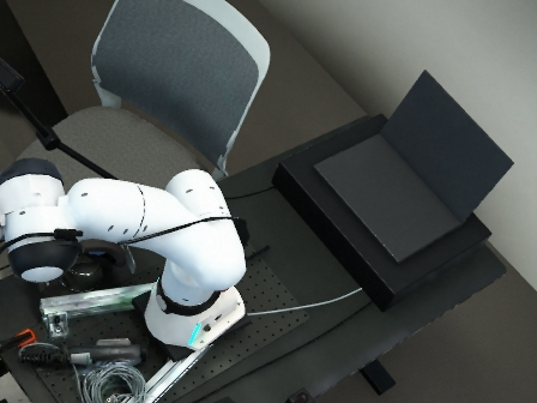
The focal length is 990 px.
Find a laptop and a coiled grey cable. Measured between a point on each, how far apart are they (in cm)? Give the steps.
Laptop: at (450, 170), depth ≈ 248.9 cm
Coiled grey cable: at (96, 391), depth ≈ 202.4 cm
Difference across the image ≈ 92.0 cm
Depth difference = 248.9 - 202.4 = 46.5 cm
Distance = √(difference across the image² + depth difference²) = √(92.0² + 46.5²) = 103.1 cm
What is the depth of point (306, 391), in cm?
218.1
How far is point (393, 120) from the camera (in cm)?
255.6
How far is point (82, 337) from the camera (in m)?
2.115
